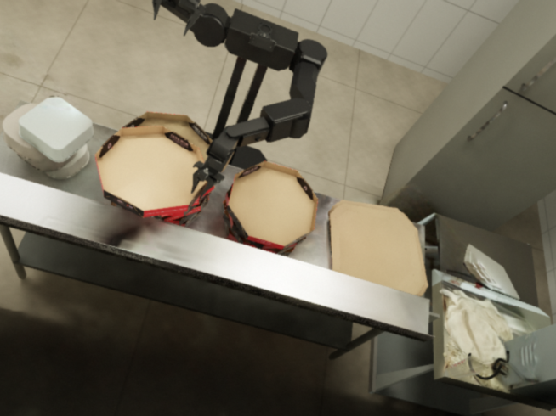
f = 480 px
> Determine whether the pizza box located at (258,189) is wider than 20 centimetres. Answer yes or no.
yes
